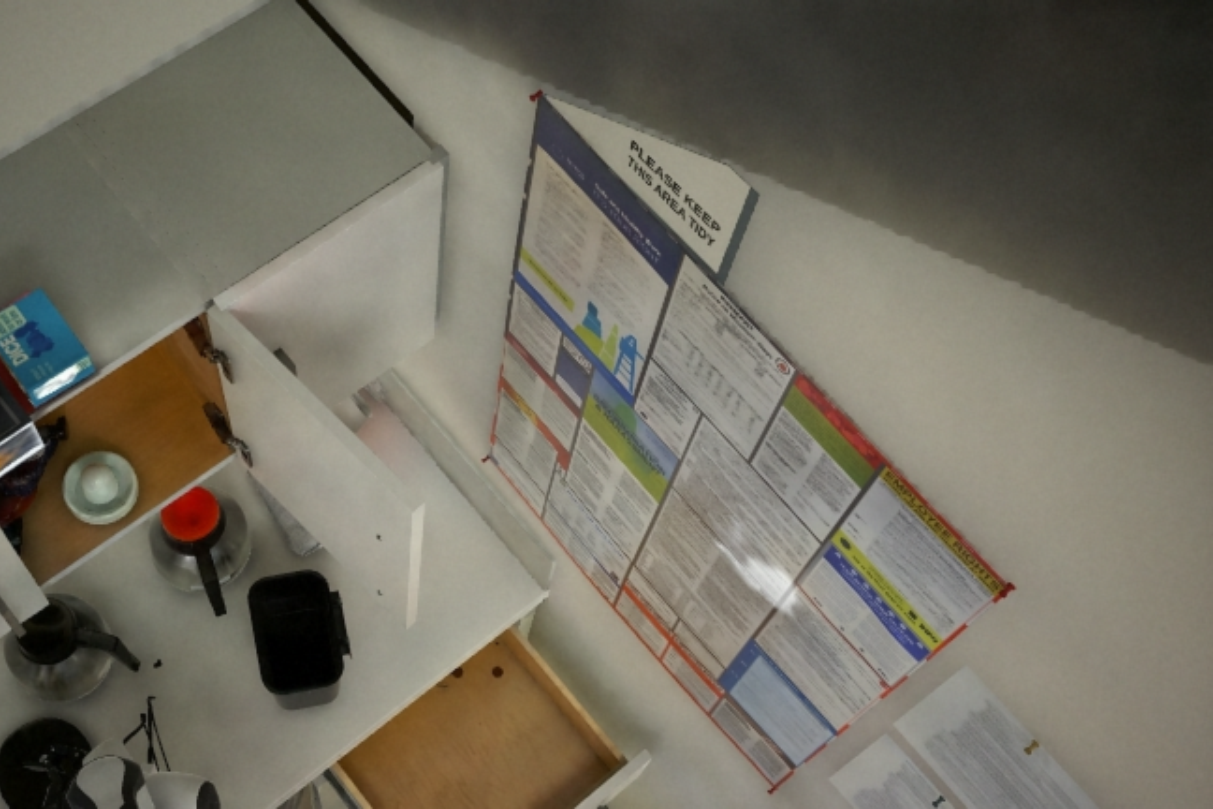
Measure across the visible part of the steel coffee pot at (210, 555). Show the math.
True size: about 17.4 cm
Endpoints: (174, 586), (233, 499)
Apparent size = sqrt((233 - 174)^2 + (586 - 499)^2) = 105 px
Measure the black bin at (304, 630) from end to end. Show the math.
True size: about 21.6 cm
Endpoints: (290, 573), (312, 705)
Apparent size = sqrt((312 - 290)^2 + (705 - 573)^2) = 134 px
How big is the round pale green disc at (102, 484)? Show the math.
True size: about 10.2 cm
Endpoints: (73, 514), (127, 460)
Apparent size = sqrt((127 - 73)^2 + (514 - 460)^2) = 76 px
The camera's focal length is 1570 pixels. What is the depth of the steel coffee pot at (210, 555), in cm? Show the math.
Distance from the camera = focal length * true size / apparent size = 1570 * 17.4 / 105 = 260.2 cm
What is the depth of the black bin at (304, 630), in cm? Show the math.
Distance from the camera = focal length * true size / apparent size = 1570 * 21.6 / 134 = 253.1 cm
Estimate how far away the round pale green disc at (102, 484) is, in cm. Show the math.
Distance from the camera = focal length * true size / apparent size = 1570 * 10.2 / 76 = 210.7 cm
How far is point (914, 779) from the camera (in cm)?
185.7
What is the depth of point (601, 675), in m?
2.699
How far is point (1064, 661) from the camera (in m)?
1.425
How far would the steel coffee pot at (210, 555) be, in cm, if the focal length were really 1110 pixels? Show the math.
Distance from the camera = focal length * true size / apparent size = 1110 * 17.4 / 105 = 183.9 cm
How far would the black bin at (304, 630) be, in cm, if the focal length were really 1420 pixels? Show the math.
Distance from the camera = focal length * true size / apparent size = 1420 * 21.6 / 134 = 228.9 cm
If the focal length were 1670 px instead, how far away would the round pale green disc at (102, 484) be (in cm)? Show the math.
Distance from the camera = focal length * true size / apparent size = 1670 * 10.2 / 76 = 224.1 cm
